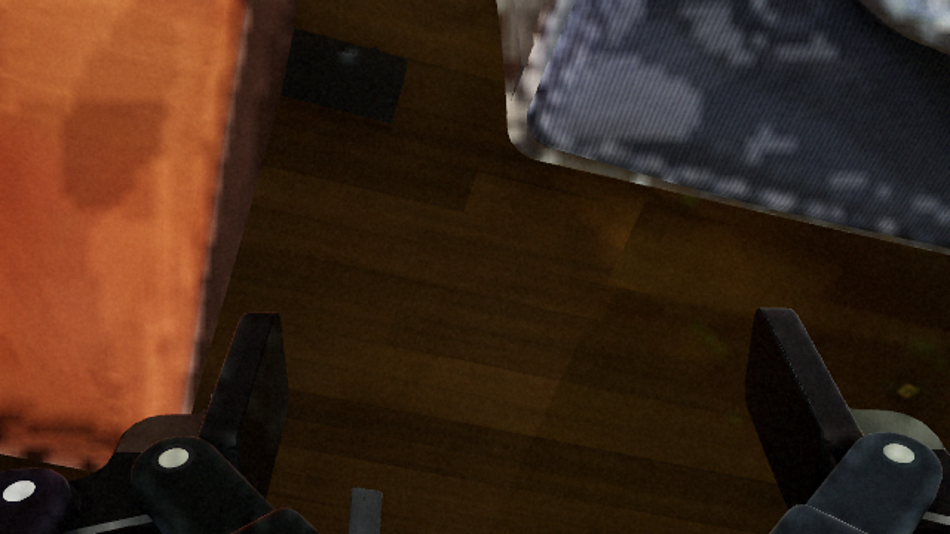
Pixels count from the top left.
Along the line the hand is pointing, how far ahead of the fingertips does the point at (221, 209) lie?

16.7 cm

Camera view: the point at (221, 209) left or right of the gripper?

Left

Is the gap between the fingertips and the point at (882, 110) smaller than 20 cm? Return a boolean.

False

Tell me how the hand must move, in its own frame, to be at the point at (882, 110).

20.3 cm right; 7.7 cm down; 31.6 cm forward

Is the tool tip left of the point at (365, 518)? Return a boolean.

False

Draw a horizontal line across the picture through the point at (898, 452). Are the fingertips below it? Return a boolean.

False

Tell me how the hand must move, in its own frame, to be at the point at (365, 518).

7.0 cm left; 29.1 cm down; 24.1 cm forward

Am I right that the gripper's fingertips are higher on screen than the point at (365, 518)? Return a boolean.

True

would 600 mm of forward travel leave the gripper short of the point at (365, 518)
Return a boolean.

False

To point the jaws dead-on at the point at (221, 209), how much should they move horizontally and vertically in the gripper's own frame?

10.4 cm left; 6.1 cm down

